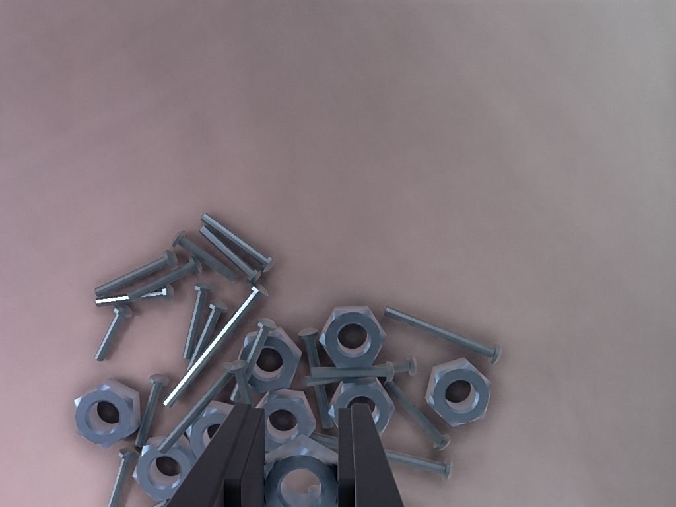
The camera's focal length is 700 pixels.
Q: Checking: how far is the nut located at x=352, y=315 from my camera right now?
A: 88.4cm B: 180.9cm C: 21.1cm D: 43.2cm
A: C
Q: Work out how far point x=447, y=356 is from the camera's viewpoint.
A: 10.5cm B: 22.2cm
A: B
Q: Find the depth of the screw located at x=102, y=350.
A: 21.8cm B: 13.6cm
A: A
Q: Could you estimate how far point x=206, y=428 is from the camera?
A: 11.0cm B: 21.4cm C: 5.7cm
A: B
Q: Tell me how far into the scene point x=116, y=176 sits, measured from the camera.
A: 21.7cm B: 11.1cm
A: A
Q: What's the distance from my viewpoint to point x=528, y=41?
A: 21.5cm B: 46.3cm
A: A
